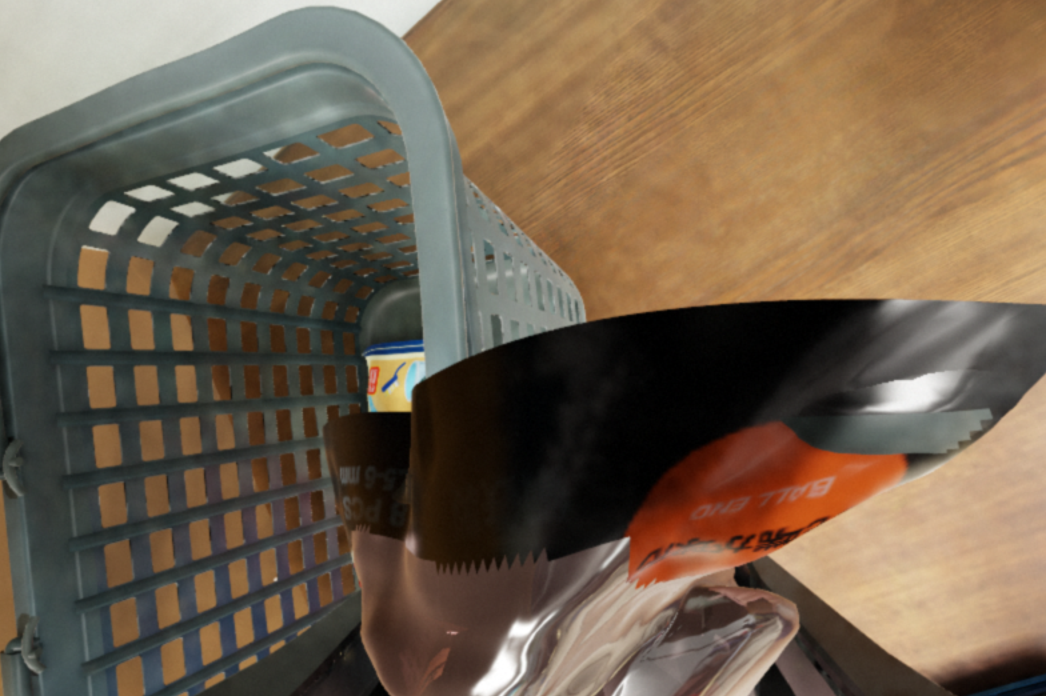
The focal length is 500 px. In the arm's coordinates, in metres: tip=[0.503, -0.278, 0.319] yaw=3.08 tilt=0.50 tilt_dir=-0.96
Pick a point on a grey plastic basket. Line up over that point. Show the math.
Grey plastic basket: pixel (210, 126)
Where the gripper would land: (721, 413)
Offset right in the image ≈ -0.208 m
Offset up in the image ≈ 0.146 m
Image right, in the arm's axes = (cos(yaw), sin(yaw)) = (cos(3.08), sin(3.08)) = (-0.998, 0.062)
Image up, in the arm's axes = (-sin(yaw), cos(yaw)) = (-0.062, -0.998)
Move = offset right × image right + offset up × image up = -0.208 × (-0.998, 0.062) + 0.146 × (-0.062, -0.998) = (0.199, -0.159) m
Goal = tip + move = (0.503, -0.278) + (0.199, -0.159) = (0.702, -0.437) m
Length of the move = √(0.199² + (-0.159)²) = 0.255 m
Lined up already (within 0.02 m)? 0.255 ≥ 0.02, so no
